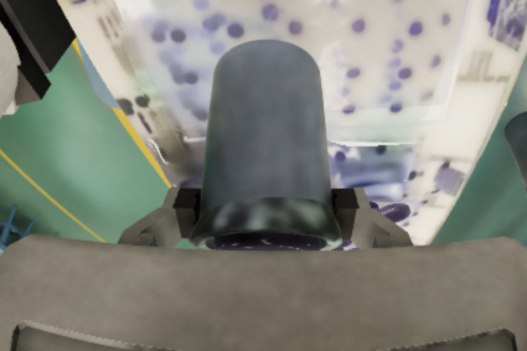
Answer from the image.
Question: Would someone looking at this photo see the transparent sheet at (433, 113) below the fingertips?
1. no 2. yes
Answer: 1.

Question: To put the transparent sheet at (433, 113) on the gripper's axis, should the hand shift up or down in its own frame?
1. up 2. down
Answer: 2.

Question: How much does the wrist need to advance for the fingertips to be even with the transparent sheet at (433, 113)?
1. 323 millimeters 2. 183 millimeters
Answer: 2.

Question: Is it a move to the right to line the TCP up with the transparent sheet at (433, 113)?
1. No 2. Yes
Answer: 2.

